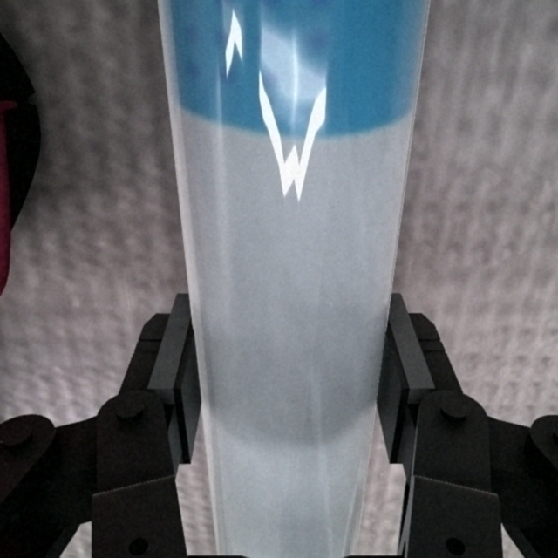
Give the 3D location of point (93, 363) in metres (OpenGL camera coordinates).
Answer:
(-0.059, -0.027, -0.173)

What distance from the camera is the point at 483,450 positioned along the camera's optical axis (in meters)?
0.09

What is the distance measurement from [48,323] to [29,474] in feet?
0.28

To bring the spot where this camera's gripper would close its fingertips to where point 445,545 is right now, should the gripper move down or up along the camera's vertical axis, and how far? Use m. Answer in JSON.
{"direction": "down", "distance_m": 0.021}

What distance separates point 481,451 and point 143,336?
7.6 cm

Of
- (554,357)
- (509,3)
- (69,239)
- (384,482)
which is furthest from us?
(384,482)

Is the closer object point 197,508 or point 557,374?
point 557,374

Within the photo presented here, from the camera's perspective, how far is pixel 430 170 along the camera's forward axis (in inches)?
5.45

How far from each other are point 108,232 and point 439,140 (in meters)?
0.09

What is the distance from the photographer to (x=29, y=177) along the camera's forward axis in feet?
0.45

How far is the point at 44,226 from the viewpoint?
5.79 inches

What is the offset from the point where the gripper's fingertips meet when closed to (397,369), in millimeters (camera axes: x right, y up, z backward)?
(22, -4, 28)

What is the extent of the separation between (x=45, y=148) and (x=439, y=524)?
0.399ft

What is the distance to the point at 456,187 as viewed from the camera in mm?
141

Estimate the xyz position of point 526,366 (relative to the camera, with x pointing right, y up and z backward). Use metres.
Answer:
(0.080, -0.028, -0.173)

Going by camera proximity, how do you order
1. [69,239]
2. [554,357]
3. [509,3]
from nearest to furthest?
1. [509,3]
2. [69,239]
3. [554,357]

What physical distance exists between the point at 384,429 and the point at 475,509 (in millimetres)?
46

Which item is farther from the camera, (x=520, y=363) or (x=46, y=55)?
(x=520, y=363)

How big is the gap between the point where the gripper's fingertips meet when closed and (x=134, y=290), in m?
0.05

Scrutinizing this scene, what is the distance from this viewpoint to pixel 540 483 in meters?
0.09

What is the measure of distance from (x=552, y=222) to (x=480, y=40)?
5.4 centimetres

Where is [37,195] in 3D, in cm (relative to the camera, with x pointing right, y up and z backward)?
(-6.4, 2.2, -14.2)

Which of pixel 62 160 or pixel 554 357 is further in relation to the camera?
pixel 554 357

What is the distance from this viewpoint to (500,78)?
12.6 cm

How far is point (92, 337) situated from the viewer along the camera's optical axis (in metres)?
0.17

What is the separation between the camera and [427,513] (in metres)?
0.07

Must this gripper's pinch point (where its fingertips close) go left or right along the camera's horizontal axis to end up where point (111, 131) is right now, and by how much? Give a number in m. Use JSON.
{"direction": "left", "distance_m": 0.044}
